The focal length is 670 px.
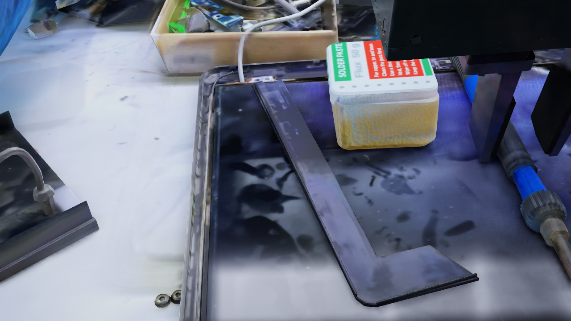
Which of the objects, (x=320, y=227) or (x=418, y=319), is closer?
(x=418, y=319)

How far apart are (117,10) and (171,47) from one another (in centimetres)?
8.2

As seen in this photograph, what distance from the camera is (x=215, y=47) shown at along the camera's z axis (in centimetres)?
41.3

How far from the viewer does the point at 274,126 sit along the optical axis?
0.361m

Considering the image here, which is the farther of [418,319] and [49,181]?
[49,181]

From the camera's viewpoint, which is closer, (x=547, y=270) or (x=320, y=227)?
(x=547, y=270)

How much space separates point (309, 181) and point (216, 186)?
46 millimetres

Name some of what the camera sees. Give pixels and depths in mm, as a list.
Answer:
- yellow flux jar (369, 132): 339 mm
- white usb cable (320, 2): 428 mm
- blue soldering iron (544, 214): 290 mm

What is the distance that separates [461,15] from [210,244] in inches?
5.78

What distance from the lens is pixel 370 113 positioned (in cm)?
33.3

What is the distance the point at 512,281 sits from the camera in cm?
28.2

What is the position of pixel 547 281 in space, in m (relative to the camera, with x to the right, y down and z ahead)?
(0.109, 0.050, 0.281)

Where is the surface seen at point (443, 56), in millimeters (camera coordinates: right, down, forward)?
(59, -39, 251)

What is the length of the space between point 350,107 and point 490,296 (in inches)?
4.38

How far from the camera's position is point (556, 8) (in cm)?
23.7

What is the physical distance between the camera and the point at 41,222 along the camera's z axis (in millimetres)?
326

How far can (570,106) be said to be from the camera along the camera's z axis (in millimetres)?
298

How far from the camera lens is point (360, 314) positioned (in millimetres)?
273
